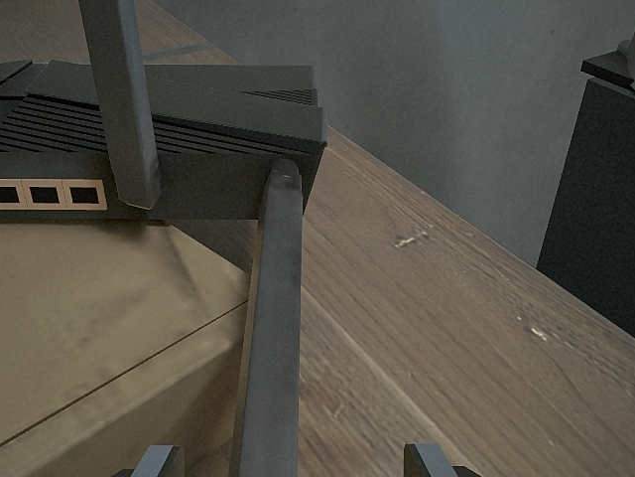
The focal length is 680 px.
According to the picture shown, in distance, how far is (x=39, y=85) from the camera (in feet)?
0.92

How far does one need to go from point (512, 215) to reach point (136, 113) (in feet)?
4.03

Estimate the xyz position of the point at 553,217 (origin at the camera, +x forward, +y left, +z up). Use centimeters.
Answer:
(62.7, -21.5, 1.9)

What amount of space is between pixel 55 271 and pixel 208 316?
61 millimetres

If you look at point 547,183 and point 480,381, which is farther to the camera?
point 547,183

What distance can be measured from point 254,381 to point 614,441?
0.17 m

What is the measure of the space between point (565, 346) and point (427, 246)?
8.7 centimetres

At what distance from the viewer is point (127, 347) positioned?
8.39 inches

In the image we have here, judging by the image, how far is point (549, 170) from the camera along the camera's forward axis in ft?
4.44

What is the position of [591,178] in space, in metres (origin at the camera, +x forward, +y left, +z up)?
(0.578, -0.231, 0.051)

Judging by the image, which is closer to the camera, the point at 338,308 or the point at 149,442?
the point at 149,442

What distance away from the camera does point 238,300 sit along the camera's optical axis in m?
0.23

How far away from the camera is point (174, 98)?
279mm

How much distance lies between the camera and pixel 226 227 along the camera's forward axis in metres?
0.37

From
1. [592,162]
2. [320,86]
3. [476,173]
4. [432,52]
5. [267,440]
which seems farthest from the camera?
[476,173]

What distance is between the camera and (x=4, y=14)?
0.65m

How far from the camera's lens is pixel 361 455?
249 millimetres
